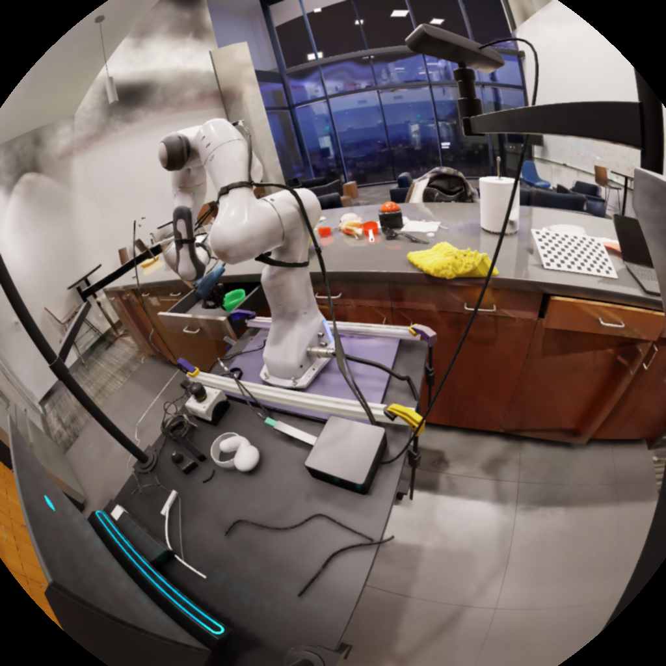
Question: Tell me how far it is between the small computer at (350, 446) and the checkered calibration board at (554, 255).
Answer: About 87 centimeters.

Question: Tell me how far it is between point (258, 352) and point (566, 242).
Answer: About 110 centimeters.

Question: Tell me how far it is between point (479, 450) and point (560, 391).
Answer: About 52 centimeters.

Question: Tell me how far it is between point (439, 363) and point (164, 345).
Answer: About 210 centimeters.

